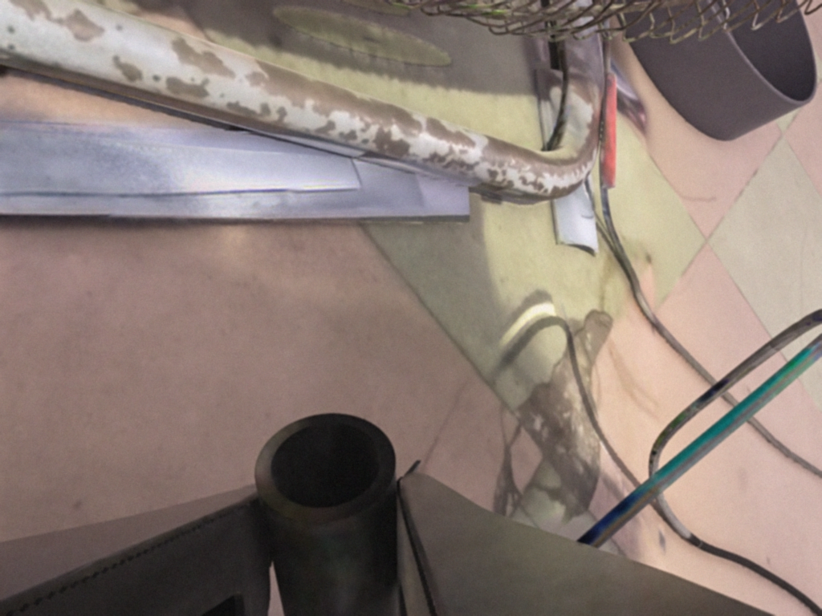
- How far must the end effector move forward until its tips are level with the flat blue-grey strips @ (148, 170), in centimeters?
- About 17.3 centimeters, forward only.
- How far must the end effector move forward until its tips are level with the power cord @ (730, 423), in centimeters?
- About 11.0 centimeters, forward only.
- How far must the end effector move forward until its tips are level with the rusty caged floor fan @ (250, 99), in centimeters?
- About 19.6 centimeters, forward only.
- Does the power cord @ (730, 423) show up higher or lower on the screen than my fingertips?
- The power cord @ (730, 423) is higher in the image.
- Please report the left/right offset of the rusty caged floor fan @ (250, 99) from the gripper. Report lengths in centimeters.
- 5.7 centimeters left, approximately.
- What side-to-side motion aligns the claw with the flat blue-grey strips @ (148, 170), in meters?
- 0.094 meters left or so.
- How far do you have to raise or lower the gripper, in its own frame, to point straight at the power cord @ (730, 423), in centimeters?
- Move 3.0 centimeters down.
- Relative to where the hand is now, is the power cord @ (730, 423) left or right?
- That's right.
